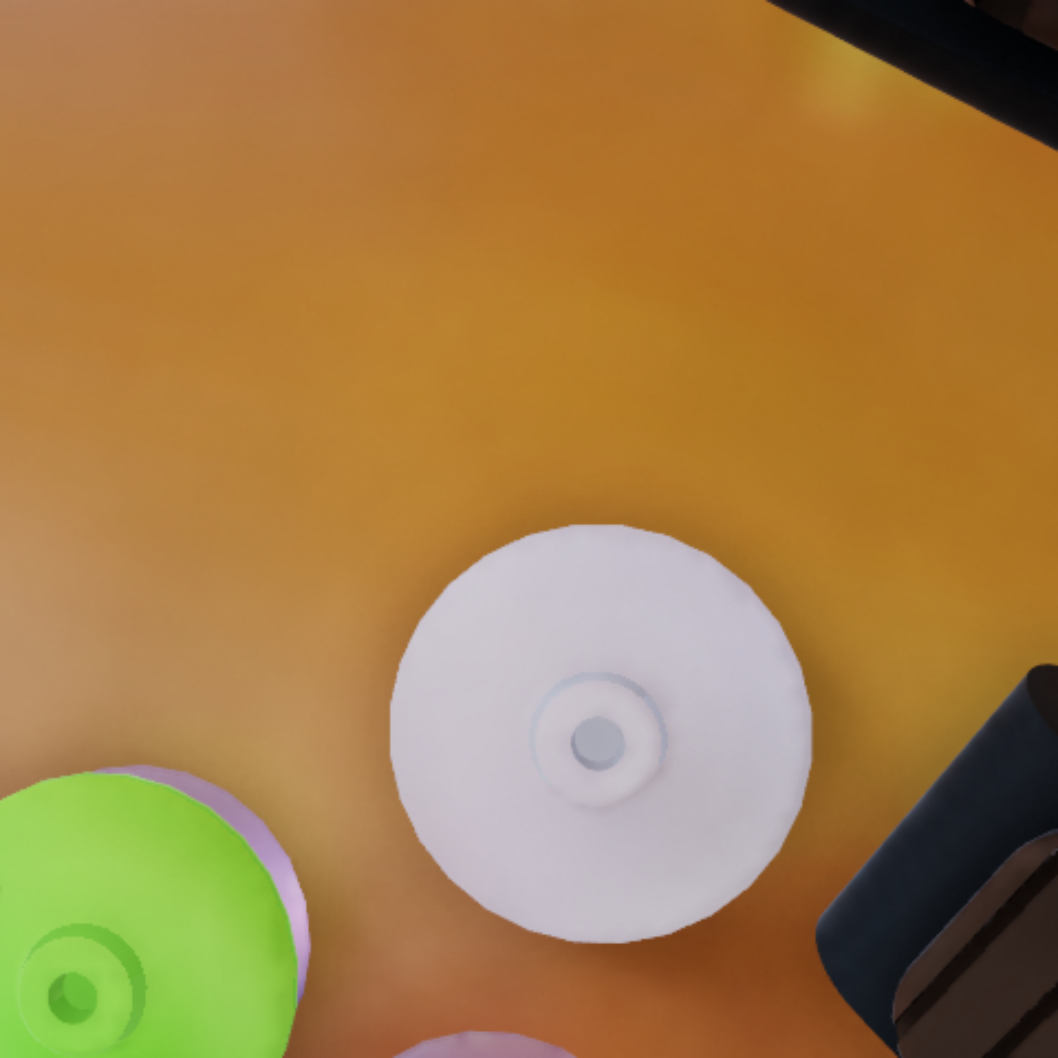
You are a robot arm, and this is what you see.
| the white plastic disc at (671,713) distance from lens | 9.1 centimeters |
